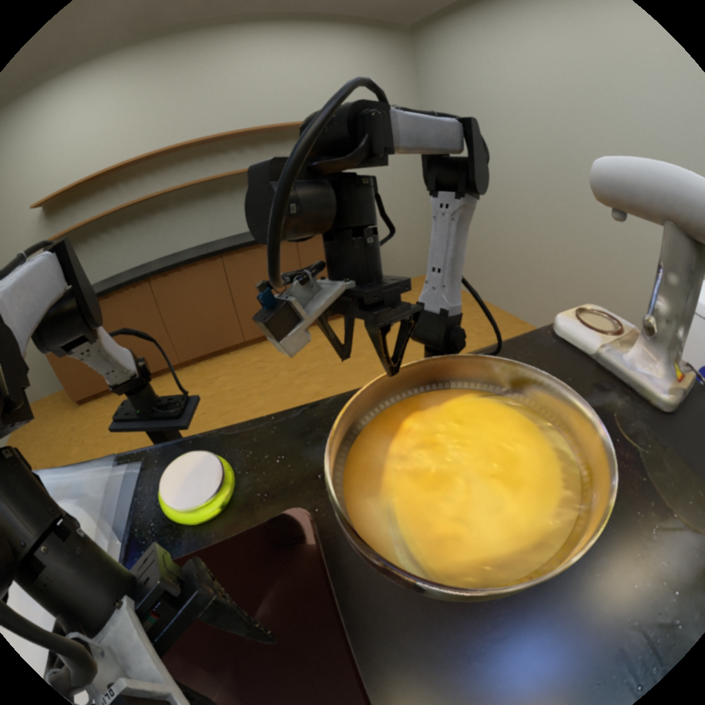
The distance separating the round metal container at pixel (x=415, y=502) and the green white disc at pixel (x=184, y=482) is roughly 0.340m.
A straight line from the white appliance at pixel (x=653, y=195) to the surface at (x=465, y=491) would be 0.639m long.
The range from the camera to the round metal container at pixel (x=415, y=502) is 0.284m.
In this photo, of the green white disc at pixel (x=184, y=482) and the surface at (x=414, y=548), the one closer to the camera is the surface at (x=414, y=548).
